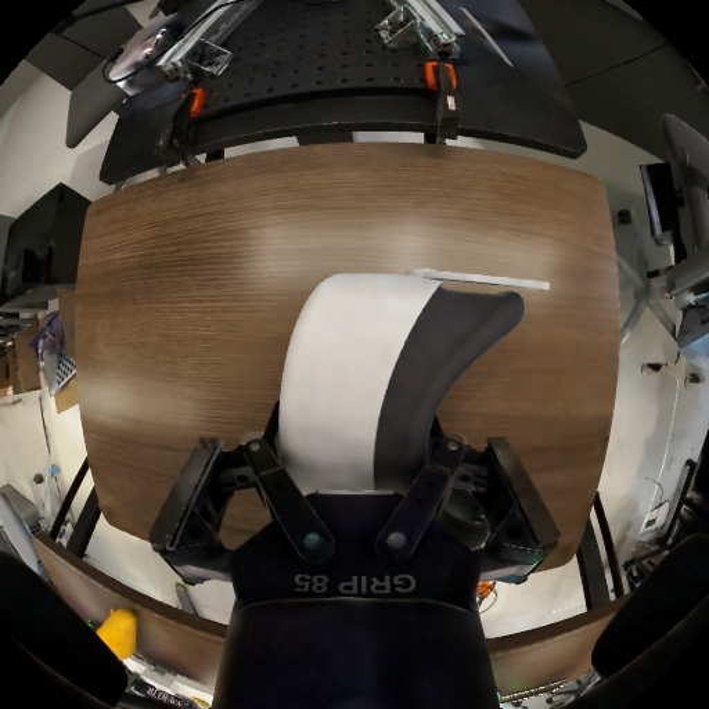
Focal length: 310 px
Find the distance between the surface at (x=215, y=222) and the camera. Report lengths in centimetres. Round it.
25 cm
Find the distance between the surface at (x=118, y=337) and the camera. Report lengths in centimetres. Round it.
27 cm
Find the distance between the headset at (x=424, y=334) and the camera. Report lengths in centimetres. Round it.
13 cm
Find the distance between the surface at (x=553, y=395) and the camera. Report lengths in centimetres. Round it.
24 cm
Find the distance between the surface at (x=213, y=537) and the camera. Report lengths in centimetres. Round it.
8 cm
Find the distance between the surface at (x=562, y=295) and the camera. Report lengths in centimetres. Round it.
23 cm
